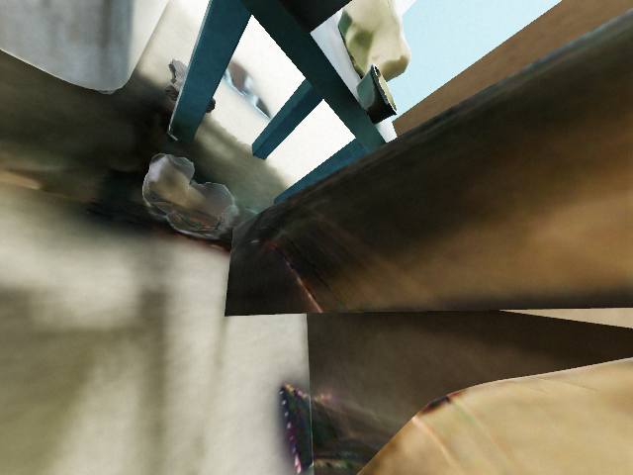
### Please tell me the depth of pixel x=450, y=240 as seen from the camera. (Unit: millimetres)
130

### Do you think pixel x=401, y=57 or pixel x=310, y=242 is closer to the camera?
pixel x=310, y=242

### Guess how far pixel x=527, y=125 is from the lens. (Unit: millimetres)
115

### Pixel x=523, y=232 or pixel x=89, y=86, farther from camera?
pixel x=89, y=86

